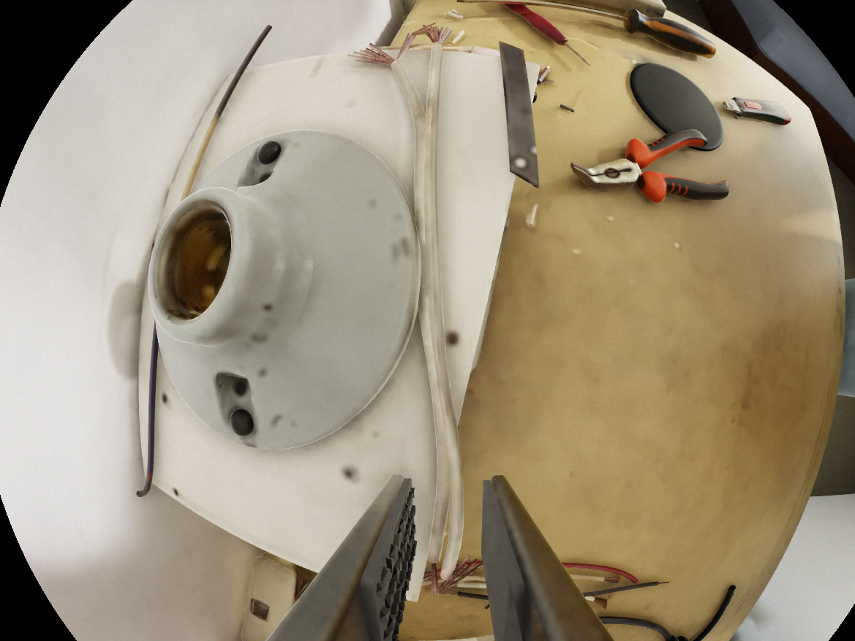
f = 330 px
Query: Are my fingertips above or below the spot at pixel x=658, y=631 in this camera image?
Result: Above.
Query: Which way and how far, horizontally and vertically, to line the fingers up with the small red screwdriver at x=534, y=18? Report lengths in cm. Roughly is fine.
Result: 8 cm right, 36 cm up.
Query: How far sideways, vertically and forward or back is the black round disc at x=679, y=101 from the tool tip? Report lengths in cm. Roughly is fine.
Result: 21 cm right, 28 cm up, 9 cm forward.
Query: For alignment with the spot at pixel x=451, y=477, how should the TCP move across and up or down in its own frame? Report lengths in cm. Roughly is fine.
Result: 0 cm right, 1 cm up.
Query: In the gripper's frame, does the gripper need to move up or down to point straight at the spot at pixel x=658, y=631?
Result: Down.
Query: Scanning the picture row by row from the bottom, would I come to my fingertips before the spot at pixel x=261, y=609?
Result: No.
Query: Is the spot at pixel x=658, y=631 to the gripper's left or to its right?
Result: Right.
